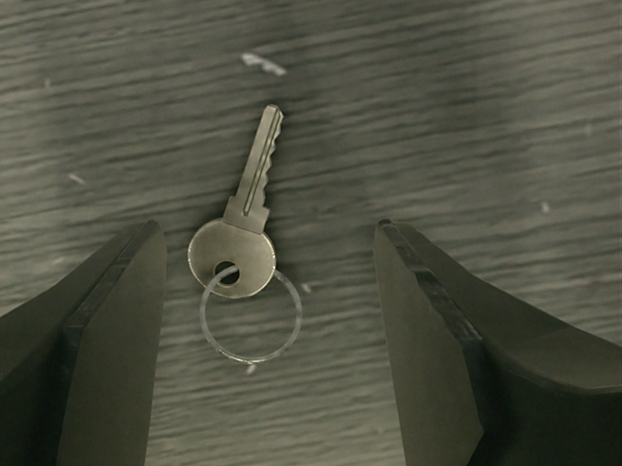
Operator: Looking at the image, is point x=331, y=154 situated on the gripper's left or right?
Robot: right
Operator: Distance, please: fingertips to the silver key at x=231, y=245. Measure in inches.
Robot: roughly 0.9 inches
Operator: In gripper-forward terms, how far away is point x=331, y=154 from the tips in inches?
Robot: roughly 0.9 inches
